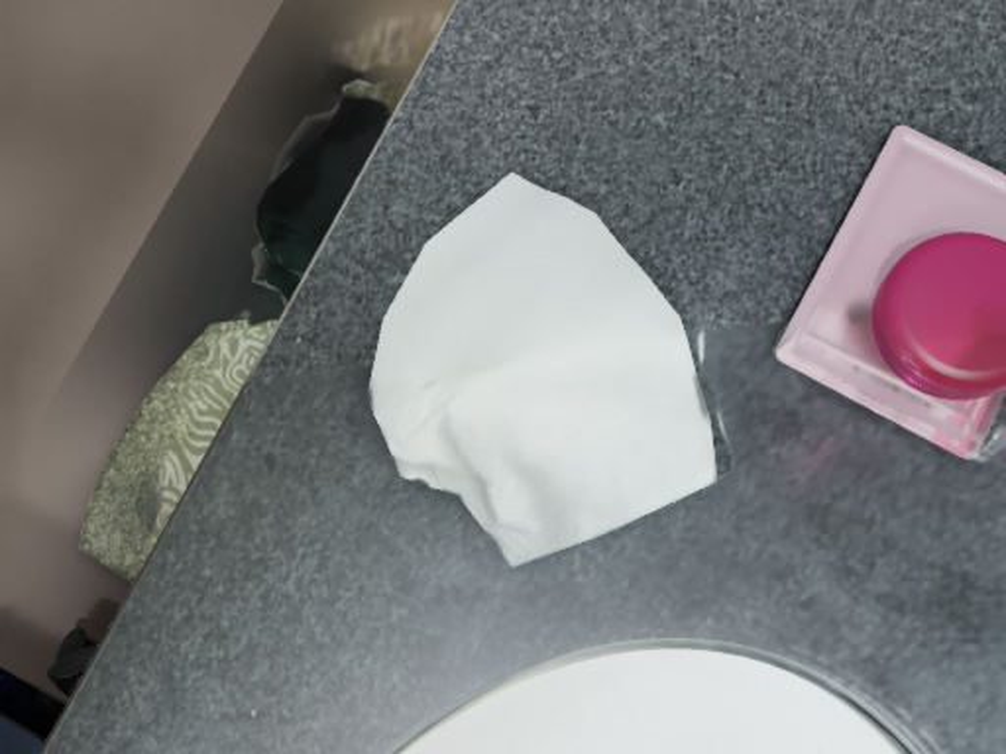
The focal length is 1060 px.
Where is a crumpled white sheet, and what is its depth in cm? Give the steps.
Location: (498, 379)
Endpoints: (421, 251), (640, 516)
Span in pixels = sqrt((640 - 421)^2 + (516 - 251)^2) = 344 px
True span ≈ 16.0 cm
Distance from the camera = focal length * true span / span in pixels = 1060 * 16.0 / 344 = 49.3 cm
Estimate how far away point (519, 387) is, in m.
0.486
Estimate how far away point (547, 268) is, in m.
0.497
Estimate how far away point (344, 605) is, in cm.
47.2
